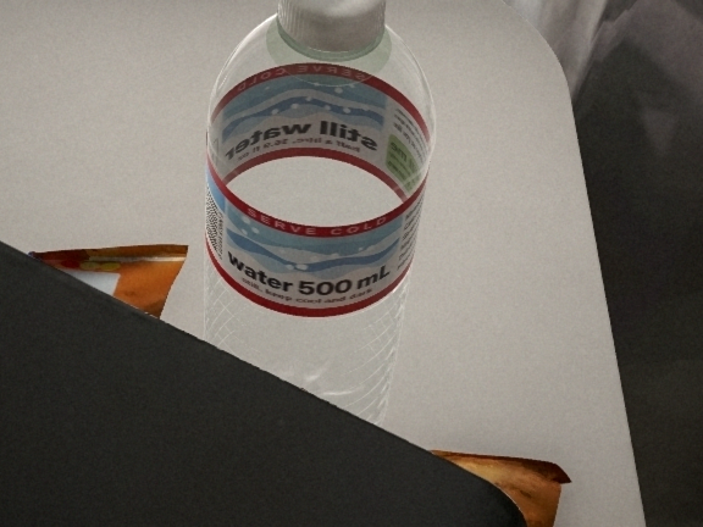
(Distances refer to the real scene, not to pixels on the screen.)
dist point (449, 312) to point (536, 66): 14 cm
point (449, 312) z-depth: 58 cm
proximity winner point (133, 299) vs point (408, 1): Point (133, 299)
